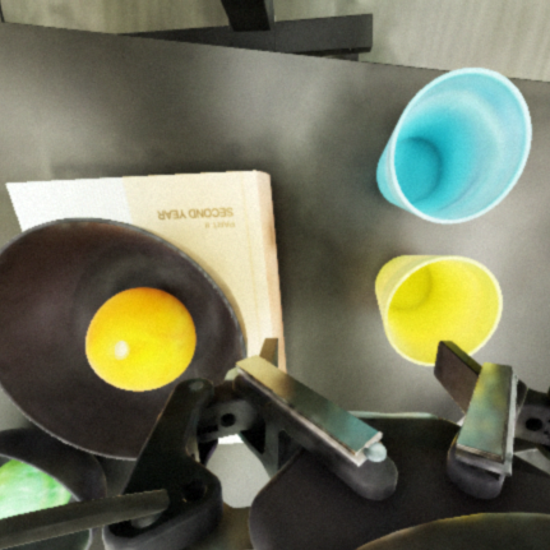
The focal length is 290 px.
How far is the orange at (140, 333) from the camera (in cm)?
20.3
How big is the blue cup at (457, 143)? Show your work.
Real size ≈ 7.6 cm
Opposite edges: (401, 116), (520, 175)
Size in pixels = √((520 - 401)² + (175 - 116)²) = 133 px
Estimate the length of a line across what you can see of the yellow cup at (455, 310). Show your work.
Real size ≈ 7.9 cm
Opposite edges: (380, 310), (501, 310)
Size in pixels = 501 - 380 = 121 px
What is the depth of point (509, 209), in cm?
25.2
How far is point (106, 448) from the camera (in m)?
0.212
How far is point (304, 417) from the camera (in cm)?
8.2
